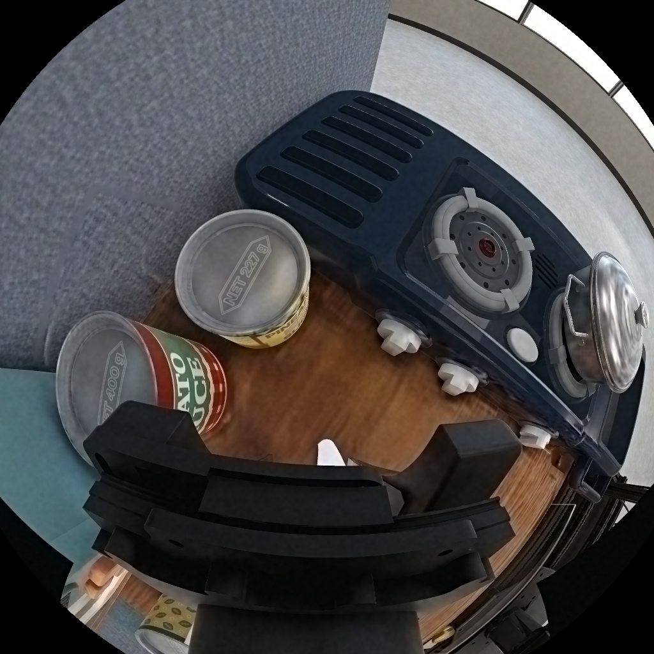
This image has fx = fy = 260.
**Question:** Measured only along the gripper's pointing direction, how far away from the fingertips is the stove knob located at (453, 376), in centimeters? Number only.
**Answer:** 1.1

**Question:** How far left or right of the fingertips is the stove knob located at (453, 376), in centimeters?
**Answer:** 8.5 to the right

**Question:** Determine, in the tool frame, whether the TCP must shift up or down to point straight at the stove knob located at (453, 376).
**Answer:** up

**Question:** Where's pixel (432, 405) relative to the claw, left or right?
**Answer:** right

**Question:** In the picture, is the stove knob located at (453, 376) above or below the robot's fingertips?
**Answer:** above

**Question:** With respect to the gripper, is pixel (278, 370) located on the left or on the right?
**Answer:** left

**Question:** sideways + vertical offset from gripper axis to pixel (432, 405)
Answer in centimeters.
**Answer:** 8.2 to the right; 2.2 up

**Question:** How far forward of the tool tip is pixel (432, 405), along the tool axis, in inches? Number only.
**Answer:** 0.9

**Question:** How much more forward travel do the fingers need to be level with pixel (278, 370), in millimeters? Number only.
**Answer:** 33

